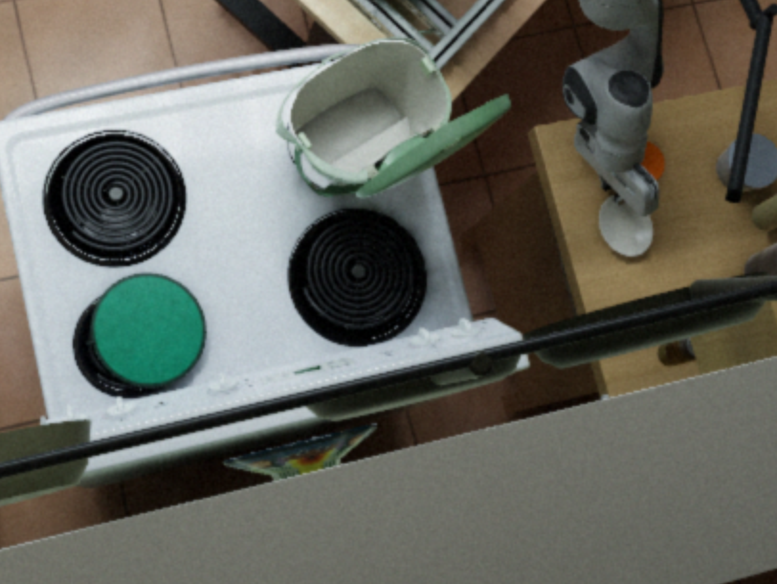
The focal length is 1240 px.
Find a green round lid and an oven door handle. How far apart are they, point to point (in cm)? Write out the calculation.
Green round lid: at (167, 326), depth ≈ 210.9 cm
Oven door handle: at (44, 104), depth ≈ 224.4 cm
Difference across the image ≈ 46.1 cm
Depth difference = 224.4 - 210.9 = 13.5 cm
Total distance = √(difference across the image² + depth difference²) = √(46.1² + 13.5²) = 48.0 cm
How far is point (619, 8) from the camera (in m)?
1.91
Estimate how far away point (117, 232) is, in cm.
218.1
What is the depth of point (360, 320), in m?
2.18
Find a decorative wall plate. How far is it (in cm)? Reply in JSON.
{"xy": [324, 445], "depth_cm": 157.4}
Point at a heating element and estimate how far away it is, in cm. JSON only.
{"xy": [117, 192], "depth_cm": 216.0}
